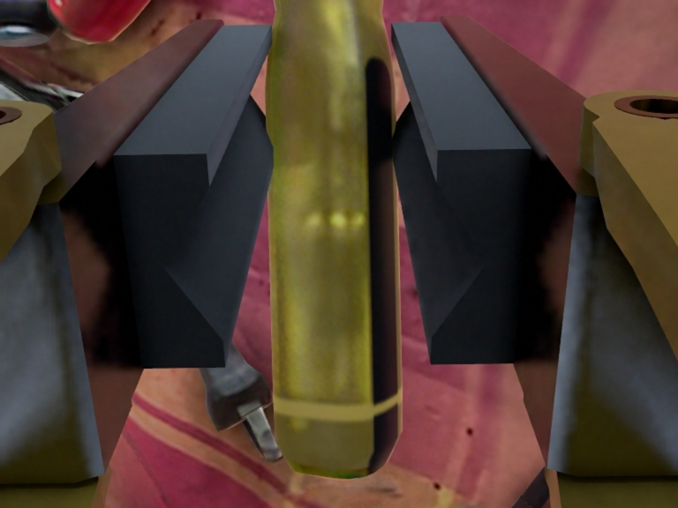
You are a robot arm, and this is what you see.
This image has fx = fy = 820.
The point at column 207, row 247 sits 81 mm from the camera.
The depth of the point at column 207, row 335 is 72 mm.
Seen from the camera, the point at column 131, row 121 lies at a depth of 72 mm.
